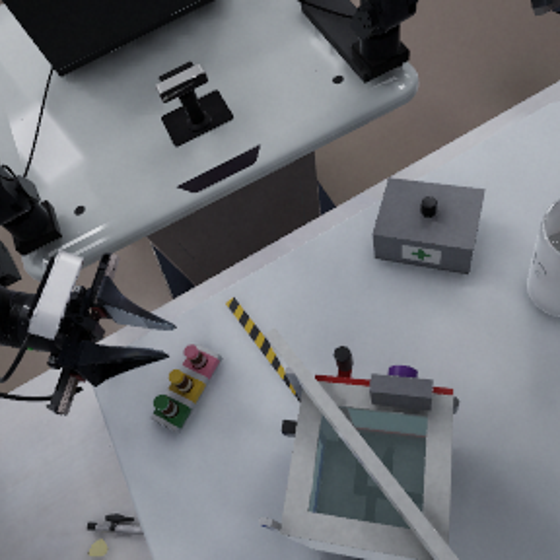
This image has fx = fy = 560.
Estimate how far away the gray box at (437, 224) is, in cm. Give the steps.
Actual size ≈ 11.3 cm
Opposite edges: (377, 214), (477, 231)
Apparent size = √((477 − 377)² + (231 − 214)²) = 101 px
Depth = focal length × actual size ÷ apparent size = 560 × 11.3 ÷ 101 = 62.7 cm
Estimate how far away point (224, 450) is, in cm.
61.7
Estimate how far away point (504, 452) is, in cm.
55.7
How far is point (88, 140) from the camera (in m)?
0.971
